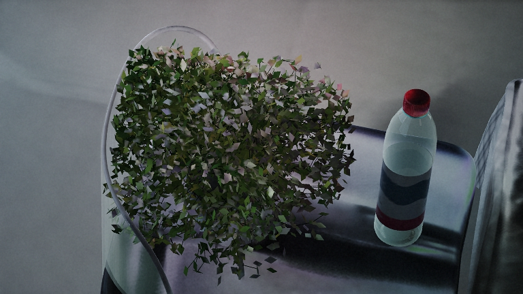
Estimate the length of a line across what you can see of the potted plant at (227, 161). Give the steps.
Actual size: about 26.4 cm
Opposite edges: (117, 147), (339, 176)
Apparent size = sqrt((339 - 117)^2 + (176 - 147)^2) = 224 px
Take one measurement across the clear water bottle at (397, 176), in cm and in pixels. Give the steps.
Actual size: about 6.1 cm
Opposite edges: (380, 174), (430, 180)
Apparent size = sqrt((430 - 380)^2 + (180 - 174)^2) = 50 px
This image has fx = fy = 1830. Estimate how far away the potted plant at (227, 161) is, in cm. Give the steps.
Depth = focal length * actual size / apparent size = 1830 * 26.4 / 224 = 215.7 cm
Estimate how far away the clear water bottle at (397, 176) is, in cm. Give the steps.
Depth = focal length * actual size / apparent size = 1830 * 6.1 / 50 = 223.3 cm
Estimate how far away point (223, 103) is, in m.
2.13
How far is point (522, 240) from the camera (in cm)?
231.6
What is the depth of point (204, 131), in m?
2.15
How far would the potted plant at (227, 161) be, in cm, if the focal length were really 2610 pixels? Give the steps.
Depth = focal length * actual size / apparent size = 2610 * 26.4 / 224 = 307.6 cm
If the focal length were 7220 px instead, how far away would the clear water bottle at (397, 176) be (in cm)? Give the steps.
Depth = focal length * actual size / apparent size = 7220 * 6.1 / 50 = 880.8 cm
